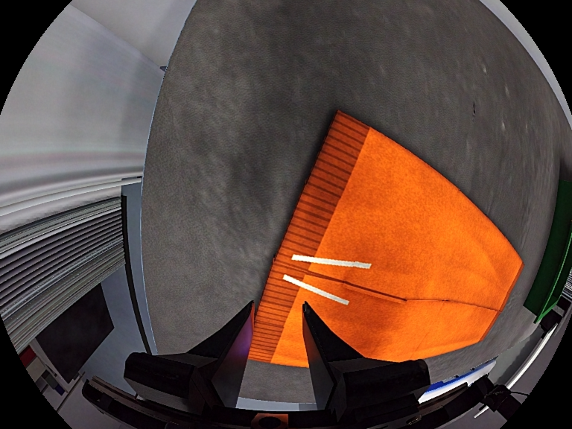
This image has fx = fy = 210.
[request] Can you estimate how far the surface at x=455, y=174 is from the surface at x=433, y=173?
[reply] roughly 4.2 cm
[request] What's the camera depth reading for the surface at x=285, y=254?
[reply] roughly 17.9 cm
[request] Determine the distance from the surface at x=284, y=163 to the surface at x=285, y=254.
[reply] roughly 7.7 cm
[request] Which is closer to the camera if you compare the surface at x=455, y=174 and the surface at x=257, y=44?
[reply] the surface at x=257, y=44
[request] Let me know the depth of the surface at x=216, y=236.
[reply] roughly 18.0 cm
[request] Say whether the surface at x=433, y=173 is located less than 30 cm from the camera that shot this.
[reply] yes
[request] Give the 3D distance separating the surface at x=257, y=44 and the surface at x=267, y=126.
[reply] roughly 8.3 cm
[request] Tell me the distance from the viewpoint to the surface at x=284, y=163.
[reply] roughly 16.7 cm
